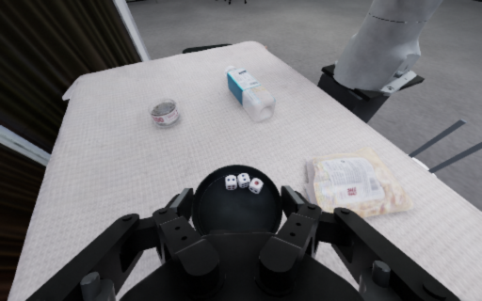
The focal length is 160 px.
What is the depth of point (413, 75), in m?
0.43
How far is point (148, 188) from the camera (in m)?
0.27
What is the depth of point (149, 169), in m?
0.29
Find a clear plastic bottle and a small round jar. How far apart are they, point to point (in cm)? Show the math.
Clear plastic bottle: pixel (249, 87), depth ≈ 34.7 cm
Small round jar: pixel (167, 109), depth ≈ 33.4 cm
Gap across the image ≈ 18.3 cm
Depth gap = 34.7 - 33.4 = 1.3 cm
Distance = √(gap across the image² + depth gap²) = √(18.3² + 1.3²) = 18.3 cm
